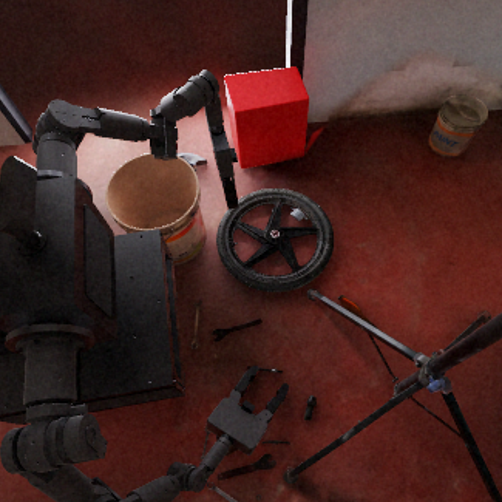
Operator: how wide would u say the red box is
I need it in m.
Robot: About 0.33 m across.
Operator: depth from camera for the red box
I need it in m.
Robot: It's roughly 1.63 m from the lens.
Operator: i need the depth for the paint bucket at (445, 135)
I need it in m.
Robot: About 1.83 m.
